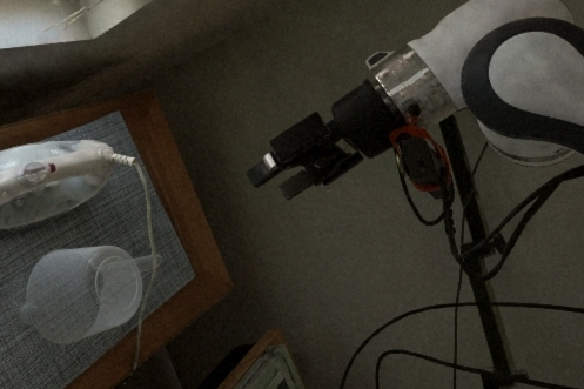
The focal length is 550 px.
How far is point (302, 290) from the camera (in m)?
1.324
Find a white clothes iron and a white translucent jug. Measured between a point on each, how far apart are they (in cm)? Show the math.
White clothes iron: at (47, 167), depth ≈ 70.1 cm
White translucent jug: at (62, 280), depth ≈ 72.7 cm
Difference across the image ≈ 15.0 cm
Depth difference = 72.7 - 70.1 = 2.6 cm
Distance = √(difference across the image² + depth difference²) = √(15.0² + 2.6²) = 15.2 cm
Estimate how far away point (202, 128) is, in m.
1.389
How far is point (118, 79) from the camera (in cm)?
126.9
